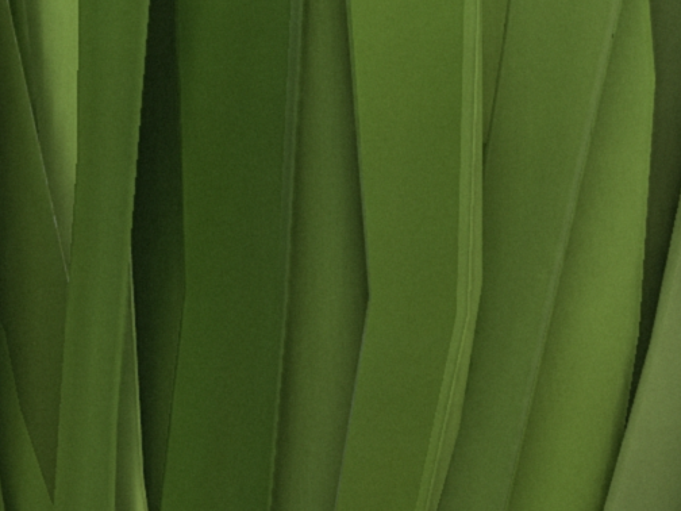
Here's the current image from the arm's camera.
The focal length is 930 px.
Q1. Looking at this photo, what's the depth of the surface at (124, 257)? A rough figure will do. Don't use digits.
A1. Two inches.

Q2. what is distance of the surface at (349, 81) to the camera
A rough figure will do. Don't use digits.
A2. Two inches.

Q3. What's the camera's distance to the surface at (0, 361)? A rough figure will do. Don't use digits.
A3. Three inches.

